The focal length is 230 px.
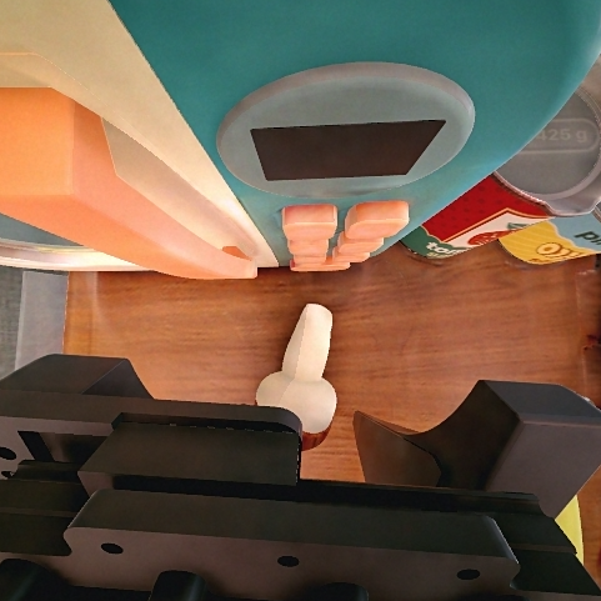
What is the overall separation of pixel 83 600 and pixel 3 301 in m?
0.269

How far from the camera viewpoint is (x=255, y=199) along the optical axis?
0.062 meters

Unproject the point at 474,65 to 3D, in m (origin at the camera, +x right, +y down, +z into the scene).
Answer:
(0.022, -0.030, 0.028)

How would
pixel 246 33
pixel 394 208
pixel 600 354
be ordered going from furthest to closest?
pixel 600 354 > pixel 394 208 > pixel 246 33

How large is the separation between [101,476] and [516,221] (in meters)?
0.146

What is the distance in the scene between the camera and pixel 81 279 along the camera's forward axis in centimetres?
17.0

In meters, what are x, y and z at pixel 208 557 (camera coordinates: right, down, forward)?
(-0.010, 0.029, 0.027)

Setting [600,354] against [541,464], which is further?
[600,354]

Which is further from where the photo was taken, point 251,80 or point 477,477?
point 477,477

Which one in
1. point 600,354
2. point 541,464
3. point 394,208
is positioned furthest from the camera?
point 600,354

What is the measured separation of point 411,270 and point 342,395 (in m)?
0.102

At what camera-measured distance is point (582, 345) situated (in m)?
0.159

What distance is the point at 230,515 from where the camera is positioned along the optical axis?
0.027m

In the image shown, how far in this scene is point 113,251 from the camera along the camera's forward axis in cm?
6.0

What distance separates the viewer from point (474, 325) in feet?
0.529

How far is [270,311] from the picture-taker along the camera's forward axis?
0.165 m

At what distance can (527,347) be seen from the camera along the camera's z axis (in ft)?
0.525

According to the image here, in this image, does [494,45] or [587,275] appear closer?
[494,45]

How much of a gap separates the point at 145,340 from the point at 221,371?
0.195 ft

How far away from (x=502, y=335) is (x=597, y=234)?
0.250ft

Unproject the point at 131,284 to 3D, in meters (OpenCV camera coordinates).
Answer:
(-0.123, -0.013, 0.168)

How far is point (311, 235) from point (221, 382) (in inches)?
5.23

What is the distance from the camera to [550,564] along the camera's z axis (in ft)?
0.094
